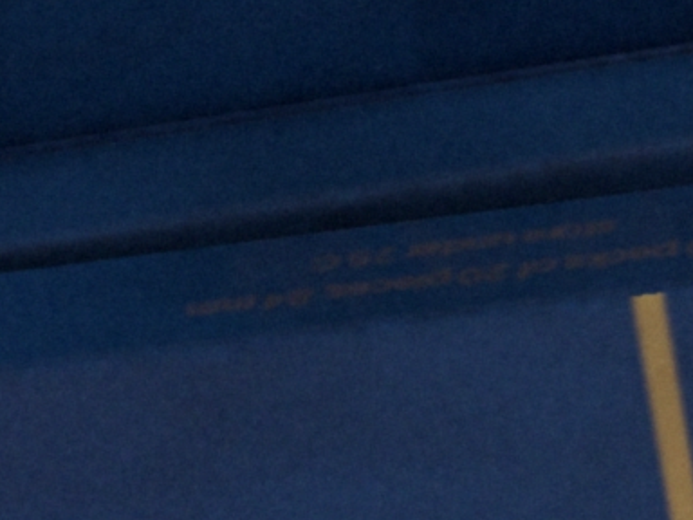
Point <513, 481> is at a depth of eighteen inches.
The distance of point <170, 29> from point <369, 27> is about one inch.
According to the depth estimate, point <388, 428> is seventeen inches from the camera.
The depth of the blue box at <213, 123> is nineteen inches.
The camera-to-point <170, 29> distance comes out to nineteen inches.
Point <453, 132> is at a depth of nineteen inches.
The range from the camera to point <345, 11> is nineteen inches.
